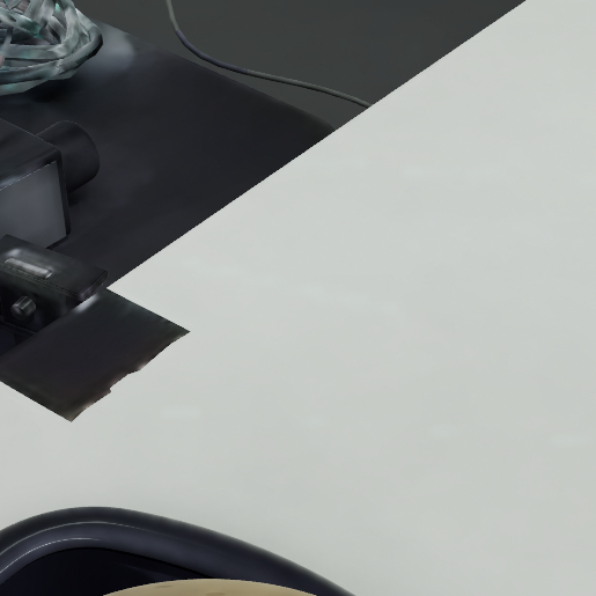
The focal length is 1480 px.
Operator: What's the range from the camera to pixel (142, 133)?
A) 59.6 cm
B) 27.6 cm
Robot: A) 59.6 cm
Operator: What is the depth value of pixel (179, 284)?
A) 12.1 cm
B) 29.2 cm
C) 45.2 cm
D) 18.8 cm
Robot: C) 45.2 cm
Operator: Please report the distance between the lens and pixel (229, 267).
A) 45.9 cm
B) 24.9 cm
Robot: A) 45.9 cm
